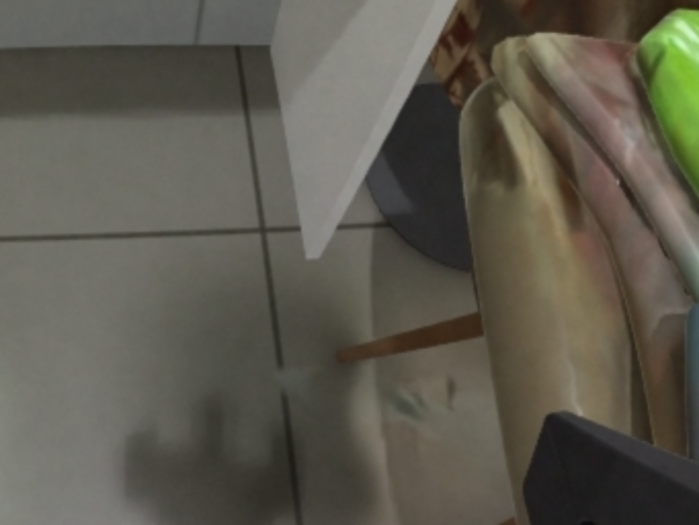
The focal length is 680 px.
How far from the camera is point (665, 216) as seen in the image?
34.1cm

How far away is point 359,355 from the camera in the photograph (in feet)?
2.68

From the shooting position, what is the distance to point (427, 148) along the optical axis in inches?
41.07

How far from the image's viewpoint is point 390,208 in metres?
0.98

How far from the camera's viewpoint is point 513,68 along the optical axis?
405 mm

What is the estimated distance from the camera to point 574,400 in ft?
1.13

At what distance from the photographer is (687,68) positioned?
336 mm

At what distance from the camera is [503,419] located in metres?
0.39

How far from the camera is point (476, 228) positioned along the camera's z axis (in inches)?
17.06
